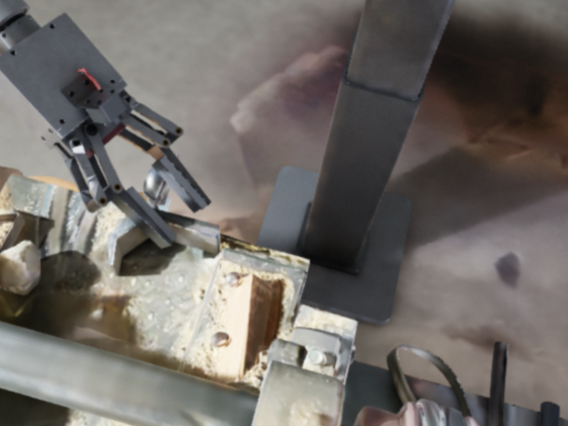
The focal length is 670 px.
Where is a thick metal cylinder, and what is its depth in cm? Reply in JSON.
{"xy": [232, 416], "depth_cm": 47.2}
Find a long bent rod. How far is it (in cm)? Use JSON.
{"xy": [494, 393], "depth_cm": 85.5}
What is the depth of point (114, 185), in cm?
57.3
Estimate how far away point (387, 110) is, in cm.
130.9
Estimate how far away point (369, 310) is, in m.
1.85
